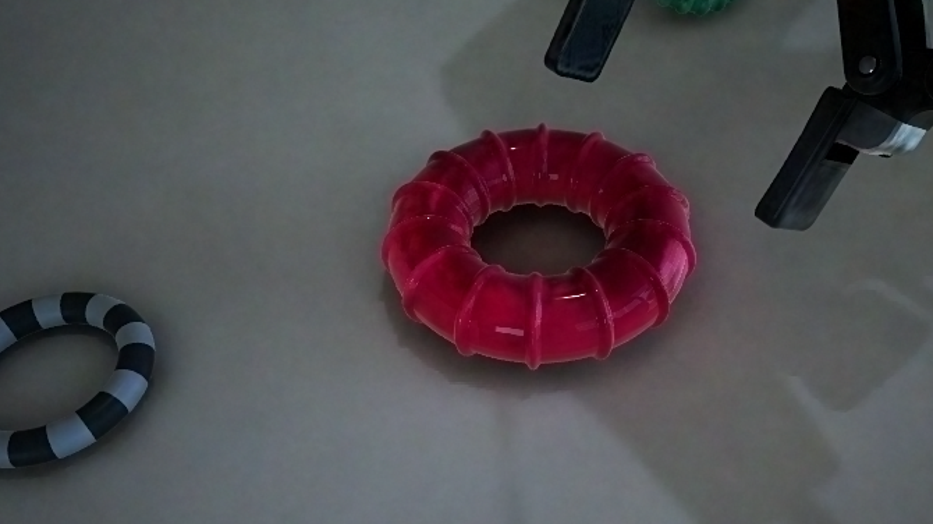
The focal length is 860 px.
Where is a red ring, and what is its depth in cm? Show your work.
Location: (586, 315)
Edge pixels: (385, 266), (689, 224)
Apparent span = sqrt((689 - 385)^2 + (266 - 224)^2) = 307 px
Actual span: about 9.1 cm
Distance = focal length * actual span / apparent span = 860 * 9.1 / 307 = 25.5 cm
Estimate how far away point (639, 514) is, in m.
0.219
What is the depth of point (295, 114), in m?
0.338
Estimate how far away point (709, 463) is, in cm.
22.8
